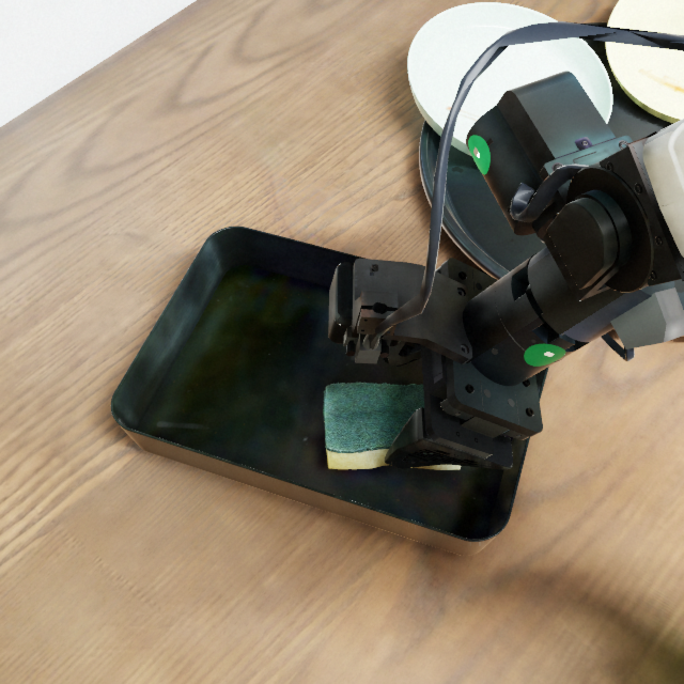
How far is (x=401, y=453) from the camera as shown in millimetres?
507

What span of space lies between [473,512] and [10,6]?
569 mm

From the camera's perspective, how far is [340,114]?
2.487 feet

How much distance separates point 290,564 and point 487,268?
26.3 centimetres

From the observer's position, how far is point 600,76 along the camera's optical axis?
2.439ft

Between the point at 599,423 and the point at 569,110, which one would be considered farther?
the point at 599,423

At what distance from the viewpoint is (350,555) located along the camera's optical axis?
52.2cm

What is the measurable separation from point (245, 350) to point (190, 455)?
0.343ft

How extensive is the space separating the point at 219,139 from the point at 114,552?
1.265 feet

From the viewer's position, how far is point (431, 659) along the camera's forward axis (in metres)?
0.48

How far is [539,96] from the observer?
1.345 feet

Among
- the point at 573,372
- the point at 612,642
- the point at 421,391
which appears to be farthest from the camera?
the point at 573,372

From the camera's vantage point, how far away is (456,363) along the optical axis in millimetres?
457

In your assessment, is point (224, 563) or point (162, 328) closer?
point (224, 563)

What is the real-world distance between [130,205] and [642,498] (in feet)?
1.52

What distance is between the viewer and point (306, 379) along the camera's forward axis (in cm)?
58.8

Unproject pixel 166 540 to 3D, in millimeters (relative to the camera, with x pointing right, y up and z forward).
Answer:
(-113, -128, 531)

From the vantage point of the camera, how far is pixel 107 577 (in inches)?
20.38

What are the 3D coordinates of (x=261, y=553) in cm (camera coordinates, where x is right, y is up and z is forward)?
(-5.1, -13.4, 52.4)

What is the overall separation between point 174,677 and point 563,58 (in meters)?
0.62

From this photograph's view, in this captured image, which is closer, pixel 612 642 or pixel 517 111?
pixel 517 111

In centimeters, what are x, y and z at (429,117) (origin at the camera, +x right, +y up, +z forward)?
(7.3, 18.8, 68.9)

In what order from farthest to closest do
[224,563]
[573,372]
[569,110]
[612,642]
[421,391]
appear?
[573,372], [421,391], [224,563], [612,642], [569,110]
